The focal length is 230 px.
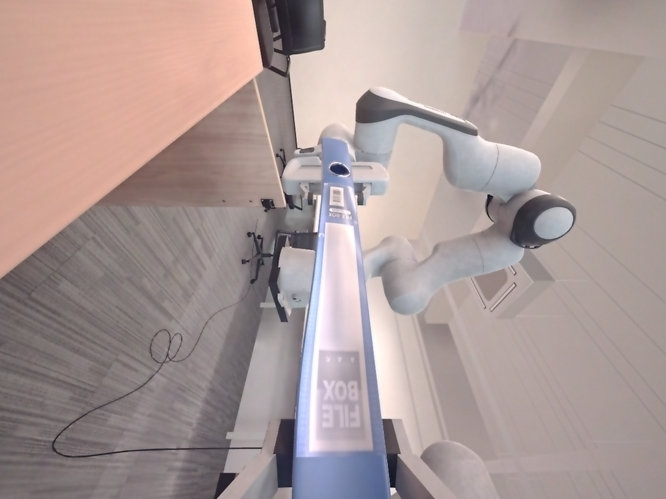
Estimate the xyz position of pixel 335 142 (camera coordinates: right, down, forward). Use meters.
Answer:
(0.003, -0.133, 0.283)

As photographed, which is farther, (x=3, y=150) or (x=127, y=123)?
(x=127, y=123)

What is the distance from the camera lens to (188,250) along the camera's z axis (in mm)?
1678

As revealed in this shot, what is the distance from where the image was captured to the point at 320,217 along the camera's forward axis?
0.600ft

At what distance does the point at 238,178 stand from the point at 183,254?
46.55 inches

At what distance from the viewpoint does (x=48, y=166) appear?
0.128 metres

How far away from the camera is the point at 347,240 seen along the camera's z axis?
17.0 centimetres

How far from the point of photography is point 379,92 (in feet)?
1.480

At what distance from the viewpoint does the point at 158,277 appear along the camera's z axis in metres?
1.397

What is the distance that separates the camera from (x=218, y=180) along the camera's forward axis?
29.35 inches

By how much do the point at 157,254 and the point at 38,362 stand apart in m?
0.664

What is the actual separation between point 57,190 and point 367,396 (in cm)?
20.1

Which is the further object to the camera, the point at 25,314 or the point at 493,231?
the point at 25,314

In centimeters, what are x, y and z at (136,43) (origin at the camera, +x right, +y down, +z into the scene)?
(-15.5, -16.4, 18.2)

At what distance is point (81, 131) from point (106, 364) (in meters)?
1.428

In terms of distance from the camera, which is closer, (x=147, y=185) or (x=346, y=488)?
(x=346, y=488)

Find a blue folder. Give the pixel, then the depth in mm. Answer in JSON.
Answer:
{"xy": [339, 310], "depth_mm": 133}

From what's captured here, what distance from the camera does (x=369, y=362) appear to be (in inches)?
4.57
